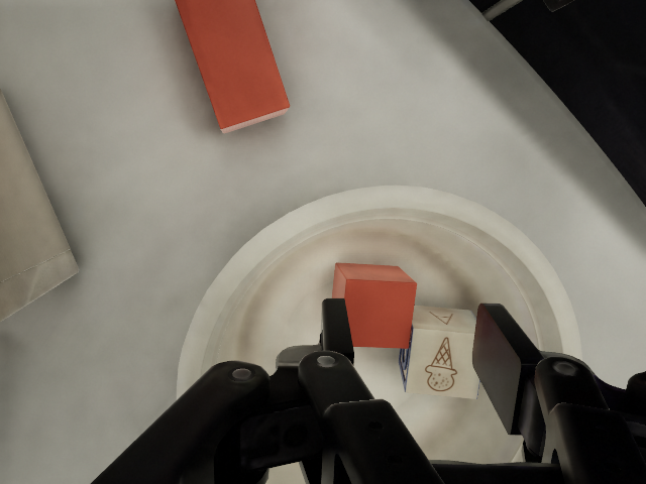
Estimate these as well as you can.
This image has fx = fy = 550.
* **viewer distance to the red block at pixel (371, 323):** 228 mm
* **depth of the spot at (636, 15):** 1048 mm
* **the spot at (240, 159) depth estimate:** 247 mm
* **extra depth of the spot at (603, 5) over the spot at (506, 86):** 777 mm
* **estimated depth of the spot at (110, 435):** 255 mm
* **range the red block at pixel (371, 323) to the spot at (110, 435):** 133 mm
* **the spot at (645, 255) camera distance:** 281 mm
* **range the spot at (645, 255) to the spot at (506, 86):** 114 mm
